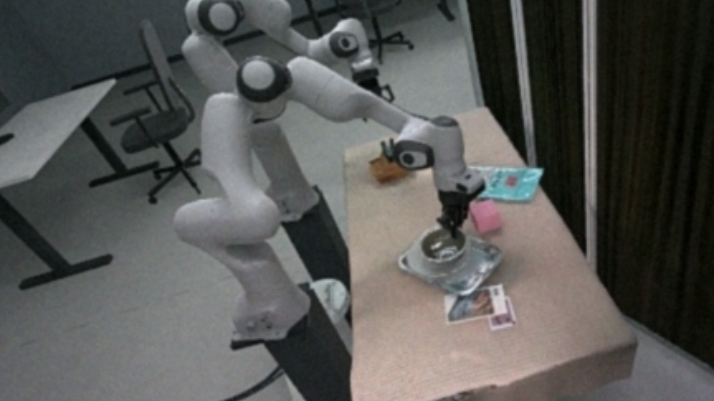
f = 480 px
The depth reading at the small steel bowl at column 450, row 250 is 132 centimeters.
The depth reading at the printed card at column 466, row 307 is 115 centimeters.
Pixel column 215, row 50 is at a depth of 139 centimeters.
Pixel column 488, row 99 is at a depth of 235 centimeters.
